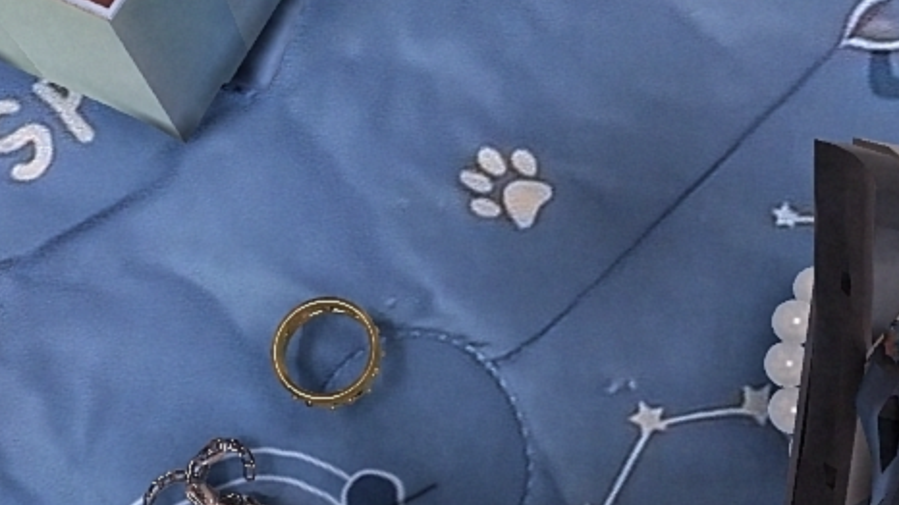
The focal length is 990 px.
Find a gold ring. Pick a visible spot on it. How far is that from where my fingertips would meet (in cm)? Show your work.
Where the fingertips would meet: pixel (389, 343), depth: about 11.7 cm
Gold ring: pixel (325, 305), depth: about 21.7 cm
Forward = object depth - fingertip depth = 21.7 - 11.7 = 10.0 cm
Right of the fingertips: about -2.3 cm
Down from the fingertips: about 0.4 cm
Distance = sqrt(forward^2 + right^2 + down^2) = sqrt(10.0^2 + (-2.3)^2 + 0.4^2) = 10.3 cm
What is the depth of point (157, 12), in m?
0.208
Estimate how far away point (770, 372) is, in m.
0.215
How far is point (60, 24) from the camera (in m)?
0.207
